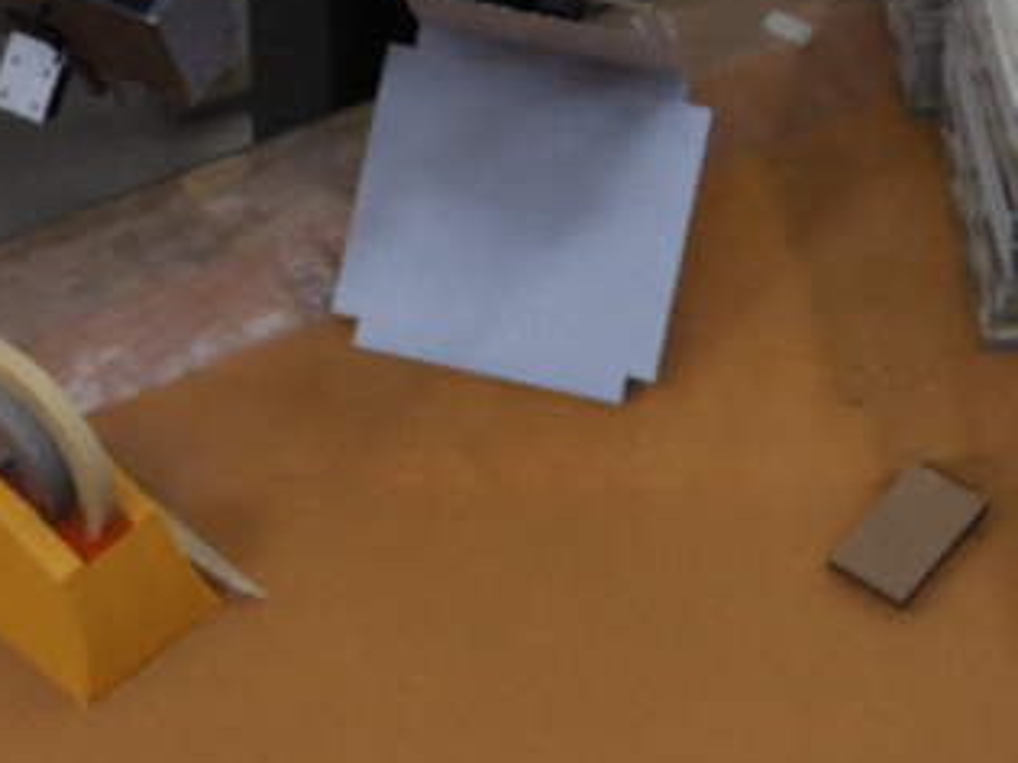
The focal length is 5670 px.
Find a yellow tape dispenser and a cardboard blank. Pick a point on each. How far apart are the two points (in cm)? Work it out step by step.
Yellow tape dispenser: pixel (59, 622), depth: about 252.6 cm
Cardboard blank: pixel (563, 237), depth: about 264.6 cm
Gap across the image: about 28.9 cm
Depth gap = 264.6 - 252.6 = 12.0 cm
Distance = sqrt(gap across the image^2 + depth gap^2) = sqrt(28.9^2 + 12.0^2) = 31.3 cm
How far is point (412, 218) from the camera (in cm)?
266.3
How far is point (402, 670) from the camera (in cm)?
254.6
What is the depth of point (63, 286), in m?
2.70
